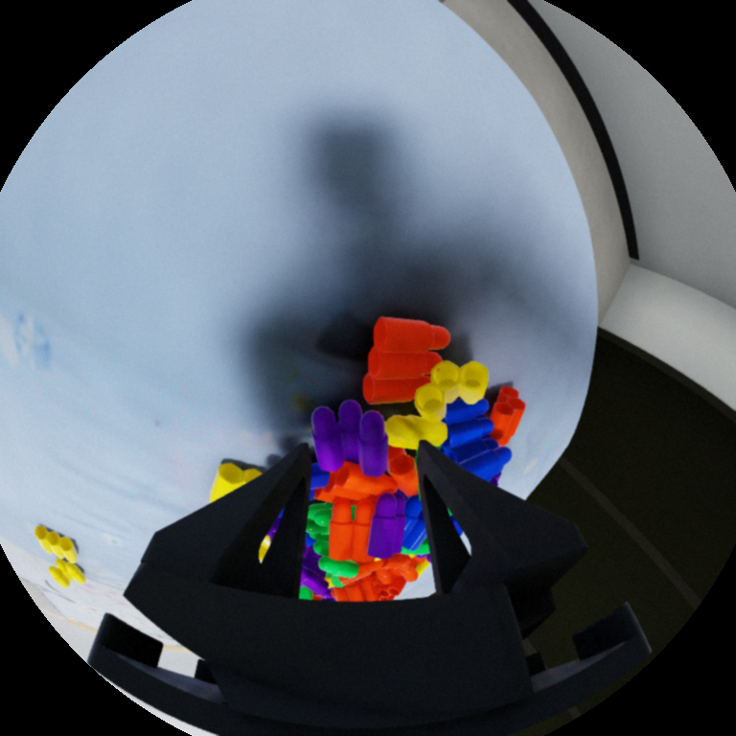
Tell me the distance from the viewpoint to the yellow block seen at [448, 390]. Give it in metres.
0.133 metres
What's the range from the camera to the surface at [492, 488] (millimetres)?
64 millimetres
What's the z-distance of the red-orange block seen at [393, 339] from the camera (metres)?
0.118 metres
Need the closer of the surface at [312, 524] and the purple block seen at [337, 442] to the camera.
the purple block seen at [337, 442]
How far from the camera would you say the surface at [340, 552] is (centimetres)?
14.0 centimetres
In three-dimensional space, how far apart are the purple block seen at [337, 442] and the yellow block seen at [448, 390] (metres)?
0.061 metres
